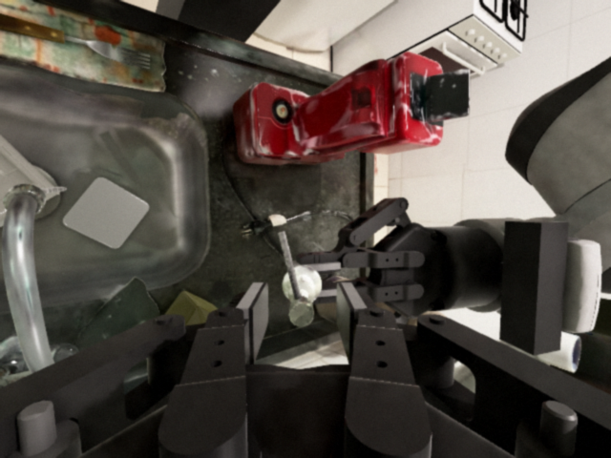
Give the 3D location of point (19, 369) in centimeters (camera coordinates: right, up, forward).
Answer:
(-32.0, -15.8, 31.5)

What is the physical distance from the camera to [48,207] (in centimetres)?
48.8

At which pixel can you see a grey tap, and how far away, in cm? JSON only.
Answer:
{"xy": [14, 254], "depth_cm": 19.6}

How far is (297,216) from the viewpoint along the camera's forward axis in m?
0.587

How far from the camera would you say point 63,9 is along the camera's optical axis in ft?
1.211

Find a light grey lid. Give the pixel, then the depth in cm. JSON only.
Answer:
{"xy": [108, 226], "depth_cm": 53.1}

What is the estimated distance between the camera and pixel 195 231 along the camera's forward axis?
57.3 cm

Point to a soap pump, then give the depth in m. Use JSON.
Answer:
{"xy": [300, 282], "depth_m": 0.179}

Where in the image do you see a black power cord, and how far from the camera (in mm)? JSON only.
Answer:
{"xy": [255, 225], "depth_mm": 532}

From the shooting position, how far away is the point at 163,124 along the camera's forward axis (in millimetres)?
558

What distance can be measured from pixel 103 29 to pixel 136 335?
1.639 feet

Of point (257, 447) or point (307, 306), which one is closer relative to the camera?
point (257, 447)

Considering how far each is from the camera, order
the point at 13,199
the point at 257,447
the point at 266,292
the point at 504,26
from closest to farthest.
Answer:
the point at 257,447, the point at 266,292, the point at 13,199, the point at 504,26

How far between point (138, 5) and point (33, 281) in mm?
1479

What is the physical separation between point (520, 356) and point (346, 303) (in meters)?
0.057

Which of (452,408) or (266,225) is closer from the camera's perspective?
(452,408)

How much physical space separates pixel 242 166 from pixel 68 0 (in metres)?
0.310

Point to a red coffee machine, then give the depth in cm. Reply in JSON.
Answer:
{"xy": [377, 100], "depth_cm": 37.0}

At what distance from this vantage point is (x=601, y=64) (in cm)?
23.1

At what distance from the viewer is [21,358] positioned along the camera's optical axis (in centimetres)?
33.3

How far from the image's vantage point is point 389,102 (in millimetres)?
380

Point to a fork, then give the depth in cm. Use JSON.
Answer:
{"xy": [25, 27], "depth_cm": 34.6}

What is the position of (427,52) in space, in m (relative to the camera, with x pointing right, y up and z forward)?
(0.584, 0.850, 1.352)
